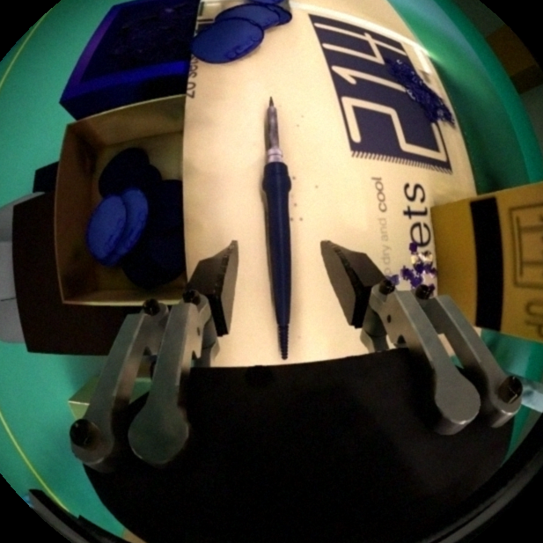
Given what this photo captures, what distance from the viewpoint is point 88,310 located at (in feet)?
1.31

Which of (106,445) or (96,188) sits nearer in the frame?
(106,445)

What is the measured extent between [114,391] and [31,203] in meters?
0.69

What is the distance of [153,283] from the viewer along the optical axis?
0.813 ft

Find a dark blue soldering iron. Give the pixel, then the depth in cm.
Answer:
(275, 187), 15.7 cm

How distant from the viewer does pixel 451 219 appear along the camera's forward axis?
18.1 centimetres

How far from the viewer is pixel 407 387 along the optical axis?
3.8cm

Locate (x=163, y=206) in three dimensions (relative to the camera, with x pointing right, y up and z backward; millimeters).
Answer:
(-125, 75, -242)

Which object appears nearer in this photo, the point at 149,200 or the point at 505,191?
the point at 505,191

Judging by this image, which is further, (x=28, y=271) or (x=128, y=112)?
(x=28, y=271)

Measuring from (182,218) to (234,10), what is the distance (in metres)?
0.28

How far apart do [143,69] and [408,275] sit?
780mm

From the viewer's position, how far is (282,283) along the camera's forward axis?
166 mm

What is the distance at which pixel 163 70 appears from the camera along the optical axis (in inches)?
16.60

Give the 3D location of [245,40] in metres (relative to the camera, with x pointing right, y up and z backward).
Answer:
(-0.026, 0.238, -0.157)

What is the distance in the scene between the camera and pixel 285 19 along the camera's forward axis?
0.17 meters

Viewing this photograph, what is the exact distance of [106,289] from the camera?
250mm

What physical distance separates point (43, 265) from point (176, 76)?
0.59 metres
